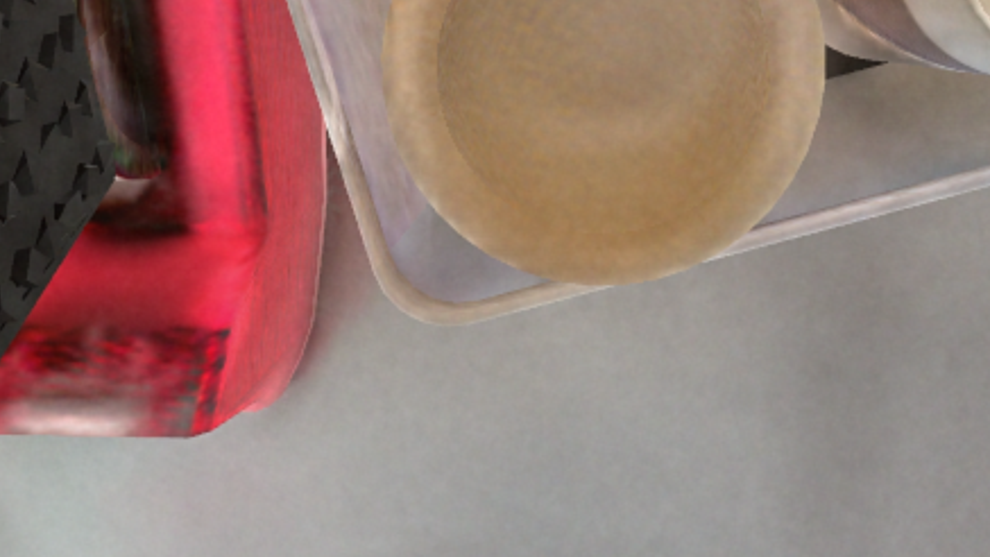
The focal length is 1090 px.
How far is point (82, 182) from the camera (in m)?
0.091
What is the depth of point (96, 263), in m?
0.260
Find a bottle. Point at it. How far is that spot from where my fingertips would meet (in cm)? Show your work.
Where the fingertips would meet: at (574, 37), depth: about 9.2 cm
Bottle: at (610, 146), depth: about 15.3 cm
Forward = object depth - fingertip depth = 15.3 - 9.2 = 6.1 cm
Right of the fingertips: about 0.9 cm
Down from the fingertips: about 1.0 cm
Distance = sqrt(forward^2 + right^2 + down^2) = sqrt(6.1^2 + 0.9^2 + 1.0^2) = 6.2 cm
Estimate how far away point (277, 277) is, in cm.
28.0
